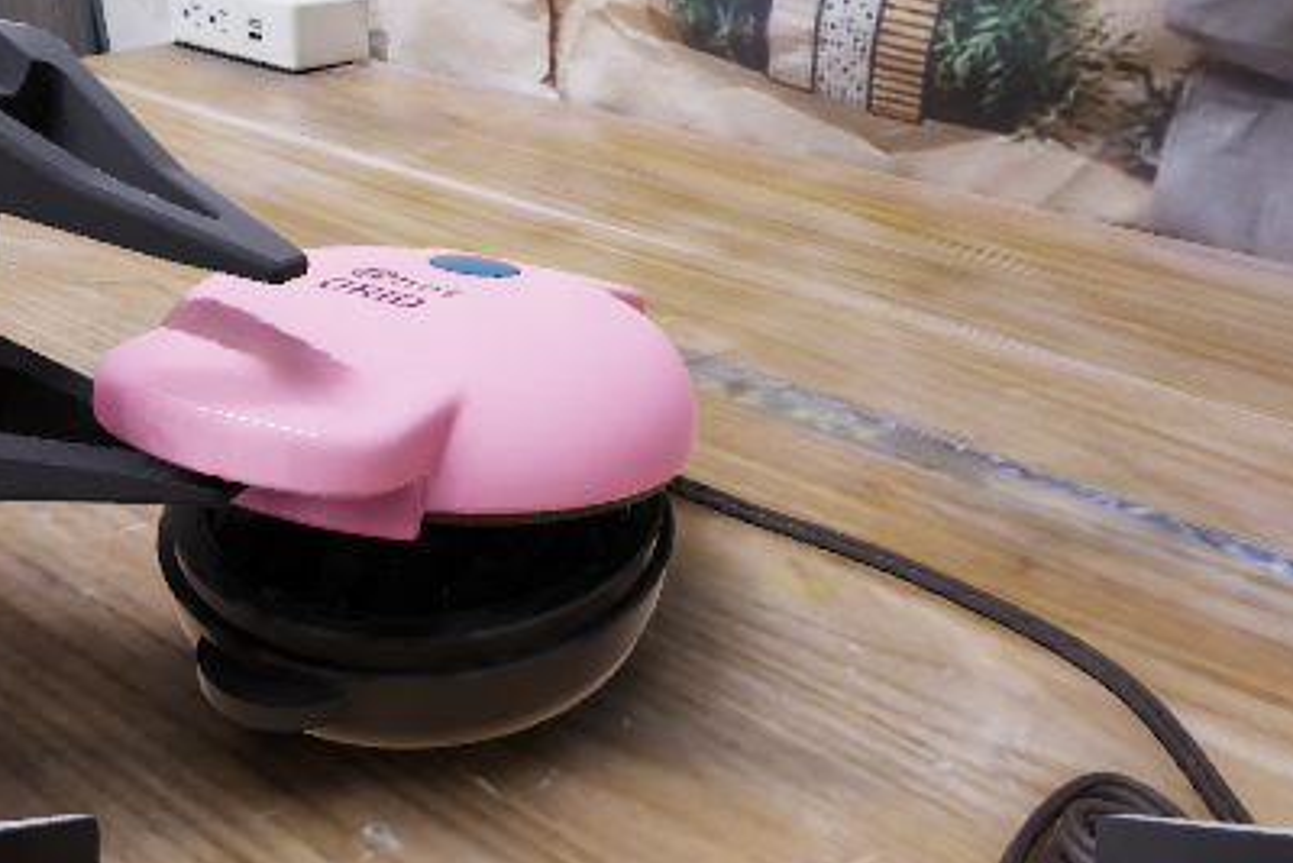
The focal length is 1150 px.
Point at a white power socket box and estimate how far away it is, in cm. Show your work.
Location: (205, 17)
Edge pixels: (168, 5), (368, 42)
Span in pixels = √((368 − 168)² + (42 − 5)²) = 203 px
True span ≈ 15.3 cm
Distance from the camera = focal length × true span / span in pixels = 1150 × 15.3 / 203 = 86.7 cm
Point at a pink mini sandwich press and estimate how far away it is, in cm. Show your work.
Location: (450, 541)
Edge pixels: (384, 746), (401, 249)
Span in pixels = √((401 − 384)² + (746 − 249)²) = 497 px
True span ≈ 10.7 cm
Distance from the camera = focal length × true span / span in pixels = 1150 × 10.7 / 497 = 24.8 cm
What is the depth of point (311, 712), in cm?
21.8
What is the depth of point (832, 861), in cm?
22.4
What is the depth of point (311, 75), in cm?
78.3
